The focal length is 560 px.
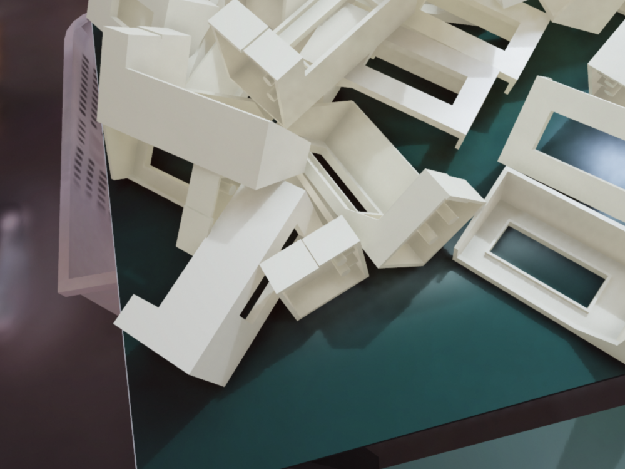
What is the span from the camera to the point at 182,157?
0.906 feet

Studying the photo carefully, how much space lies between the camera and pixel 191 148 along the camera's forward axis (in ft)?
0.893

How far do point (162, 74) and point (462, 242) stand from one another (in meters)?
0.184

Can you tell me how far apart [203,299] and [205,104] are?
0.093m

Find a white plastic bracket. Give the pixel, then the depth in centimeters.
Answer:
[212,354], 26.8 centimeters

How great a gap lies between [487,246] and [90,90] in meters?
0.945

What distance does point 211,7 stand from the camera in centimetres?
32.7

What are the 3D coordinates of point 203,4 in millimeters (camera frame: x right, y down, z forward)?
(-64, -133, 323)

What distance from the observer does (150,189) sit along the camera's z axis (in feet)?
1.161

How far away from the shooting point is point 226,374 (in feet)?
0.961

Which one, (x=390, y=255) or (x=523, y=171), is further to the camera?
(x=523, y=171)

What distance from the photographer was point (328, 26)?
12.70 inches

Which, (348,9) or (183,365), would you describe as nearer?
(183,365)

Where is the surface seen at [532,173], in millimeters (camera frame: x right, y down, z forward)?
(114, -31, 287)

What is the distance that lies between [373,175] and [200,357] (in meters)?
0.143

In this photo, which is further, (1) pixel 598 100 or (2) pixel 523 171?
(2) pixel 523 171

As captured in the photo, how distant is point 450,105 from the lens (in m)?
0.305

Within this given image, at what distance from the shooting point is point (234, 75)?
0.311 metres
